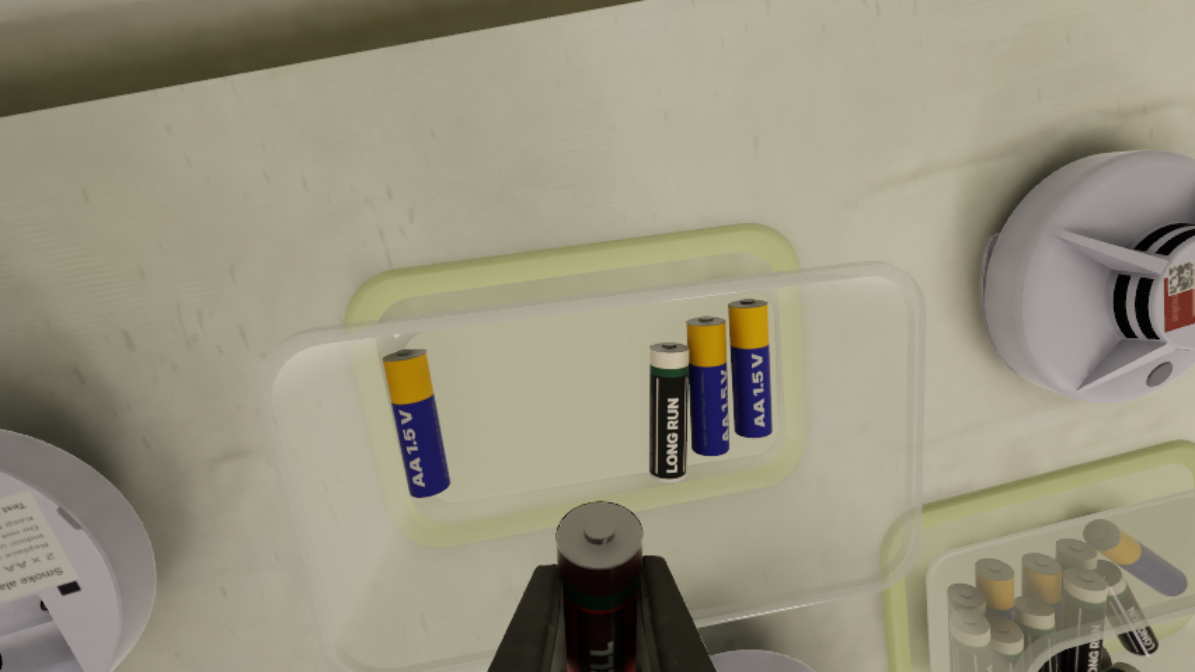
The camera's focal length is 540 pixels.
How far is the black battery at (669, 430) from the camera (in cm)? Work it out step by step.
Real size ~ 5.1 cm
Endpoints: (669, 342), (669, 482)
Apparent size = 482 - 342 = 140 px
Distance = focal length * real size / apparent size = 540 * 5.1 / 140 = 19.7 cm
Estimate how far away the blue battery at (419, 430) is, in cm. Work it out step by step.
Real size ~ 5.1 cm
Endpoints: (403, 349), (432, 495)
Apparent size = sqrt((432 - 403)**2 + (495 - 349)**2) = 149 px
Distance = focal length * real size / apparent size = 540 * 5.1 / 149 = 18.5 cm
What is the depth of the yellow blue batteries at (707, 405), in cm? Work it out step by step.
Real size ~ 5.1 cm
Endpoints: (705, 315), (709, 455)
Apparent size = sqrt((709 - 705)**2 + (455 - 315)**2) = 140 px
Distance = focal length * real size / apparent size = 540 * 5.1 / 140 = 19.7 cm
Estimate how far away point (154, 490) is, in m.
0.190
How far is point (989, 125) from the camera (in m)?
0.207
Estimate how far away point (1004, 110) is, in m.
0.206
